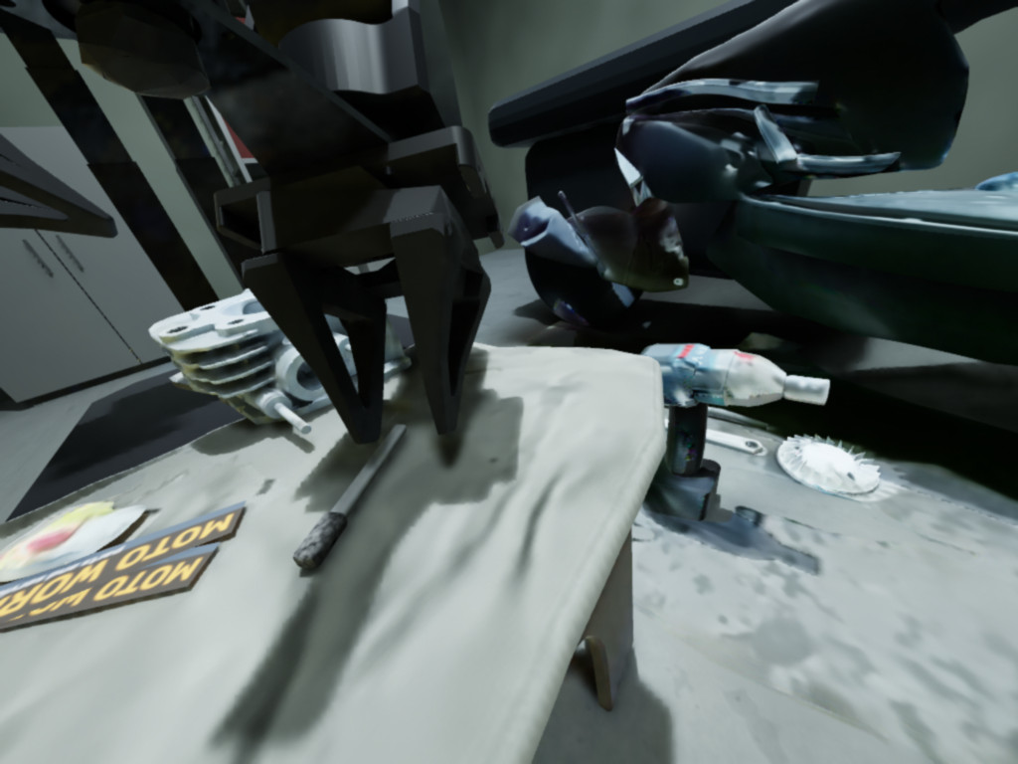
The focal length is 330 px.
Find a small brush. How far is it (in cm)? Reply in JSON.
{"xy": [327, 535], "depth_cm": 11.9}
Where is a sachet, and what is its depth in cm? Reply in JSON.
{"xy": [70, 530], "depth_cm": 15.2}
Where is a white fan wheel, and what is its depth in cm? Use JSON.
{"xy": [809, 457], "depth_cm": 50.1}
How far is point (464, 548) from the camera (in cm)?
11.2
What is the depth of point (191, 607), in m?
0.11
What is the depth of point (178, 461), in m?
0.20
